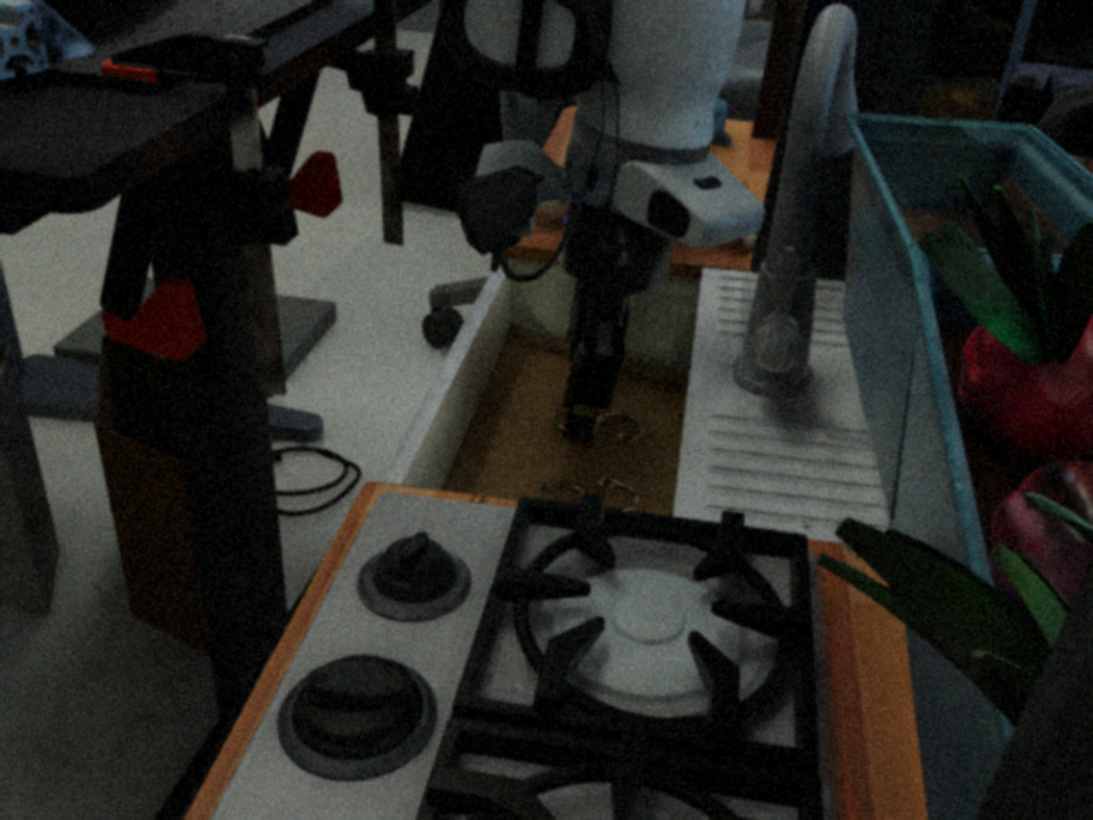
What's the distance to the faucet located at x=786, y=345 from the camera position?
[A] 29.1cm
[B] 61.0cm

B

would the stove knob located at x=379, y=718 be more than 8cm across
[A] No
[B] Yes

A

